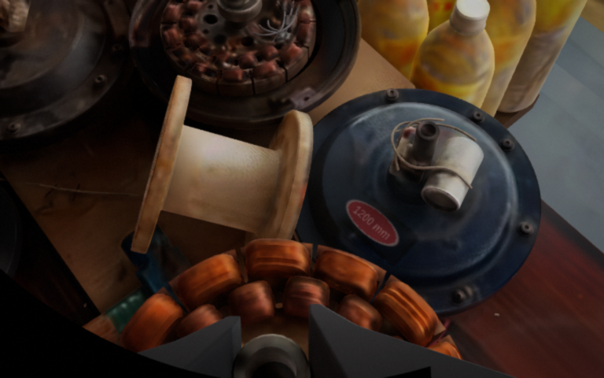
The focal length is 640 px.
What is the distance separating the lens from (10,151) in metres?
0.50

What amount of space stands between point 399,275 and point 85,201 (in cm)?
26.4

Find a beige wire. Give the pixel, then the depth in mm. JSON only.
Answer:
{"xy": [410, 124], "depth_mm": 429}

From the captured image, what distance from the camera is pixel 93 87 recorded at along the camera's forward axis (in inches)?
20.10

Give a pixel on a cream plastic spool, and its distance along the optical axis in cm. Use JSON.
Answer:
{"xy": [233, 183], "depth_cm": 42.3}

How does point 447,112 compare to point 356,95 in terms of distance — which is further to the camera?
point 356,95

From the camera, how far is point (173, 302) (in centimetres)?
21.9

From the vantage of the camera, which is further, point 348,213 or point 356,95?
point 356,95

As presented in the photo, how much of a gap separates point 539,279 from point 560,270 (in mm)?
19

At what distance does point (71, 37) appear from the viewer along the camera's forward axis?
20.15 inches

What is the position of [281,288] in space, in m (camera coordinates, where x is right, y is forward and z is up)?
(-0.007, 0.223, -0.034)

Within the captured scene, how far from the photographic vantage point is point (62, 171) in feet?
1.77

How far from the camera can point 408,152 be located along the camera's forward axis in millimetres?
425

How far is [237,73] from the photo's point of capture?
480 millimetres

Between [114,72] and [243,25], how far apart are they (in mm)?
111

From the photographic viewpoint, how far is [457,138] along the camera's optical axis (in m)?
0.42

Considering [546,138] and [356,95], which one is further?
[546,138]

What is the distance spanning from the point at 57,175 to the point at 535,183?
0.38m

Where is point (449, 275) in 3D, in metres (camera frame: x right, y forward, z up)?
(0.099, 0.434, -0.058)
